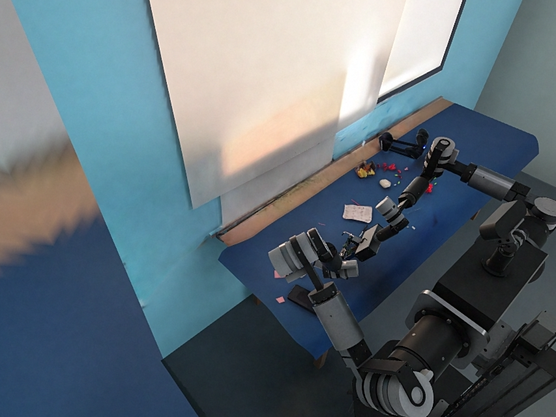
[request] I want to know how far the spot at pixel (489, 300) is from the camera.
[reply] Approx. 0.98 m
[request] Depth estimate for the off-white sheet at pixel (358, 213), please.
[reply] Approx. 1.85 m
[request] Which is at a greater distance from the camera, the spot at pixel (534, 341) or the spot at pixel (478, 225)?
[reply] The spot at pixel (478, 225)
